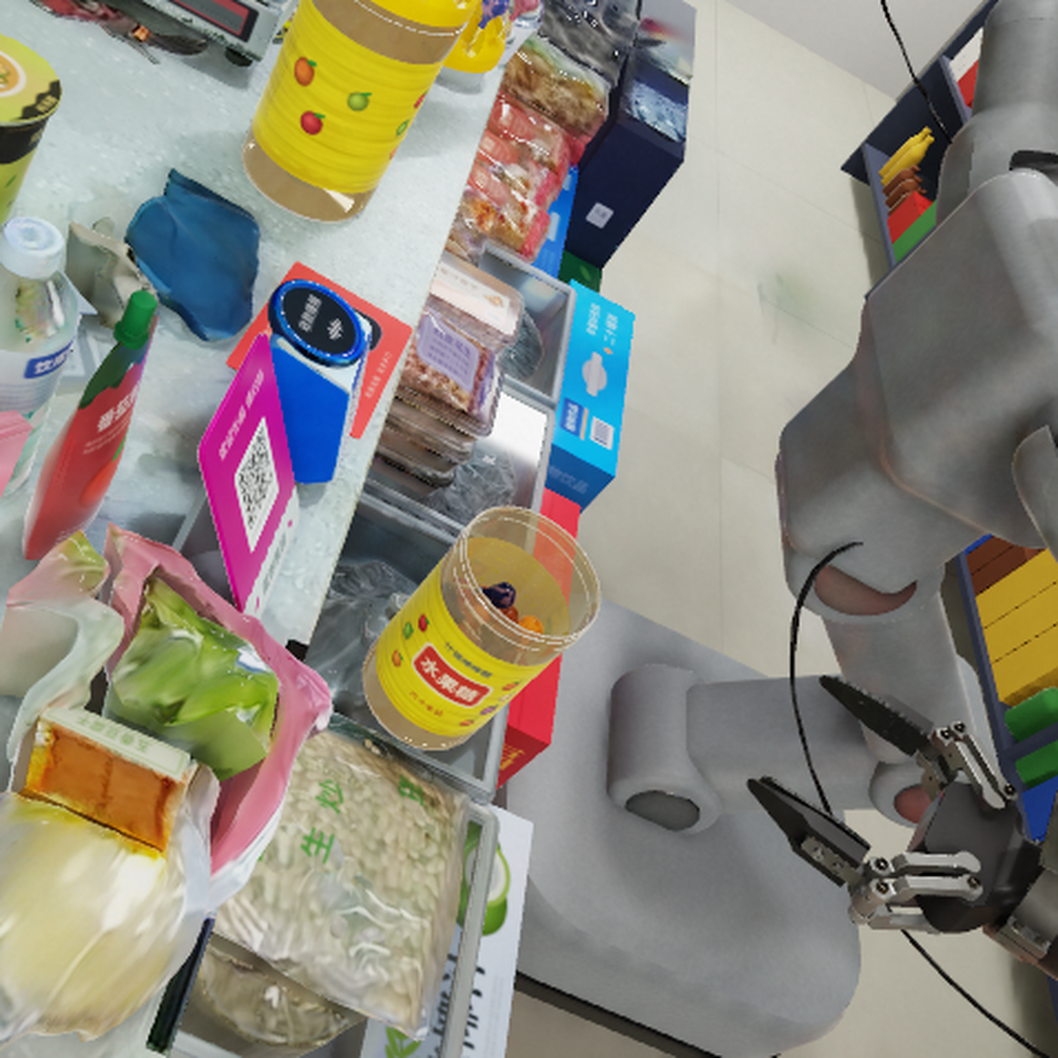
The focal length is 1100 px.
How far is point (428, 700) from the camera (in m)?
1.00
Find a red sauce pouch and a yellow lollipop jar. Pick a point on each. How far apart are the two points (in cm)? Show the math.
Red sauce pouch: pixel (105, 432), depth ≈ 60.2 cm
Yellow lollipop jar: pixel (322, 138), depth ≈ 94.1 cm
Offset in the image plane ≈ 26.9 cm
Depth offset = 94.1 − 60.2 = 33.9 cm
Straight-line distance = √(offset in the image plane² + depth offset²) = √(26.9² + 33.9²) = 43.3 cm
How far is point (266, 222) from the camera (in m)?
0.98
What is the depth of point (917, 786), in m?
1.35
